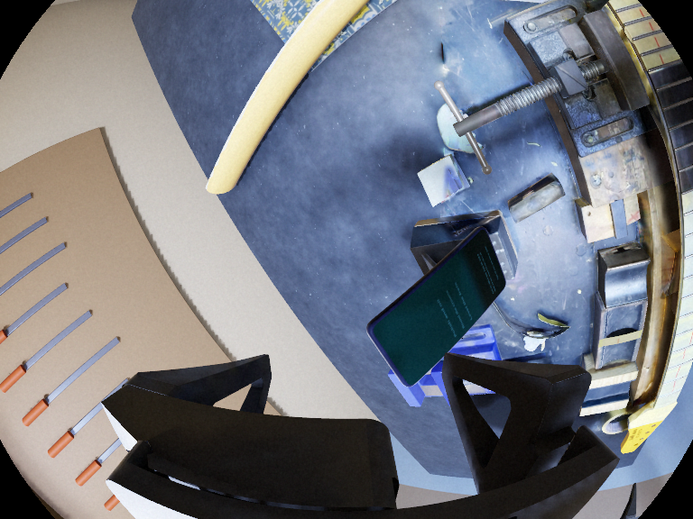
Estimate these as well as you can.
The distance between the lens and the black phone near column 426, row 309 is 20.9 cm.
The distance between the lens and the point at column 396, row 168 is 30.8 cm.
The distance between the lens and the dark grey rectangular block near column 528, row 204 is 21.9 cm.
The distance between the lens and the point at column 456, row 396 is 10.6 cm.
